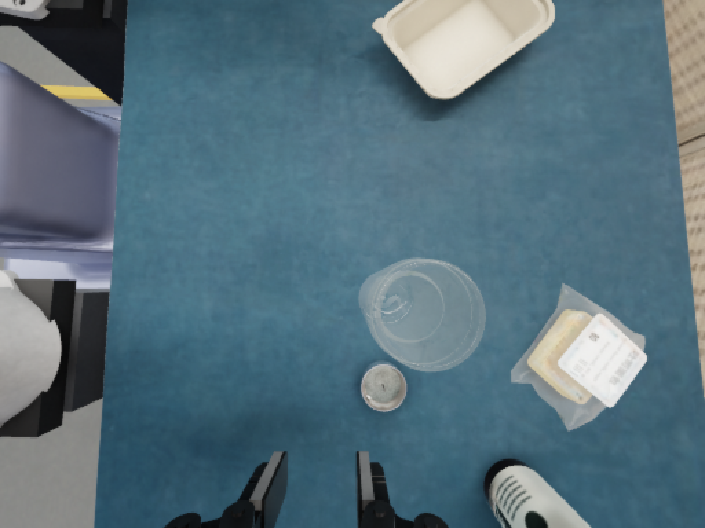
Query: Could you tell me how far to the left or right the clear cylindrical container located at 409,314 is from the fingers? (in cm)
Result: 8.0 cm right
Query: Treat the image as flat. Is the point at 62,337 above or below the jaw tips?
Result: above
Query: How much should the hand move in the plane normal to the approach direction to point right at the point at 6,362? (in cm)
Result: 31.9 cm left / 2.7 cm up
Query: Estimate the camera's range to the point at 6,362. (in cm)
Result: about 26.3 cm
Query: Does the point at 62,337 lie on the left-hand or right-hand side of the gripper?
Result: left
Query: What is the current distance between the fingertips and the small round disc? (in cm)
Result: about 17.9 cm
